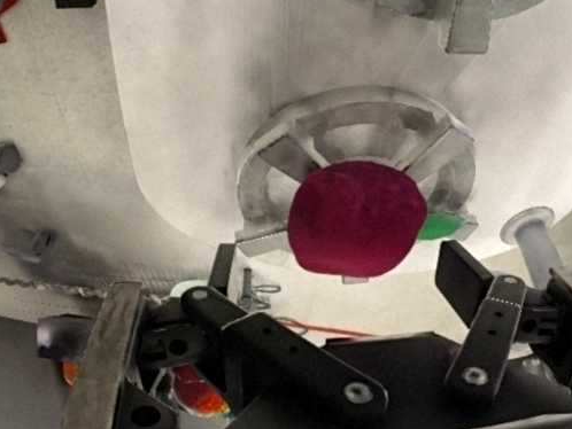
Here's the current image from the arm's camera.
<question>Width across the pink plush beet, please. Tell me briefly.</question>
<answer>From the image, the width of the pink plush beet is estimated at 5.8 cm.</answer>
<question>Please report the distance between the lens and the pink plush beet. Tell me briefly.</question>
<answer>From the viewpoint of this photo, the pink plush beet is 12.5 cm away.</answer>
